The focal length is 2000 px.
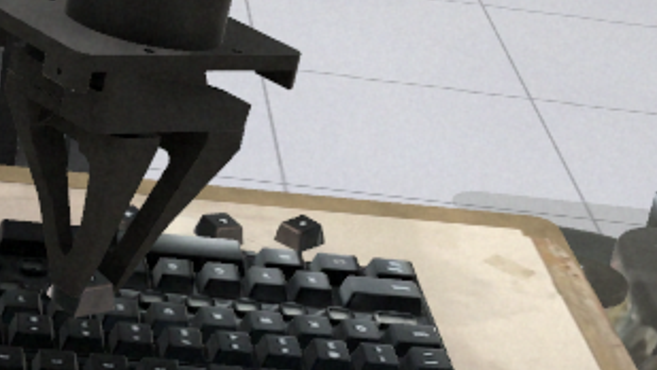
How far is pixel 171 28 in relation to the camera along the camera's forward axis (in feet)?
2.204

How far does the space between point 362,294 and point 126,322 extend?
4.29 inches

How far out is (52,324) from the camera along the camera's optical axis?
763 mm

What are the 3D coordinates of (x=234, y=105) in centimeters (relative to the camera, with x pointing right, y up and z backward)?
(-3.3, 2.8, -69.9)

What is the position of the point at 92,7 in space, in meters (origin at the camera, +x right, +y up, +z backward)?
(-0.080, 0.060, -0.673)

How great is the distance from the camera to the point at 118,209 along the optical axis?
69.1cm

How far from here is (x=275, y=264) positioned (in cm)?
83.6

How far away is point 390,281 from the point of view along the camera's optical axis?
0.840 metres

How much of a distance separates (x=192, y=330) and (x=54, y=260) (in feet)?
0.246

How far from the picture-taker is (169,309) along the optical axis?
783 mm

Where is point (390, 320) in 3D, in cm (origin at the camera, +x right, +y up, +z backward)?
(2.5, -5.5, -82.1)

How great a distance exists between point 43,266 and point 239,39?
15.2 centimetres

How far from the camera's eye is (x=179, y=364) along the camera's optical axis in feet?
2.492

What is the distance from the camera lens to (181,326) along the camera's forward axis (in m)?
0.777

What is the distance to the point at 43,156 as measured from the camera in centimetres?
71.0

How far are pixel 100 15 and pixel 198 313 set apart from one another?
0.161 meters

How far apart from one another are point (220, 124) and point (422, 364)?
0.144m
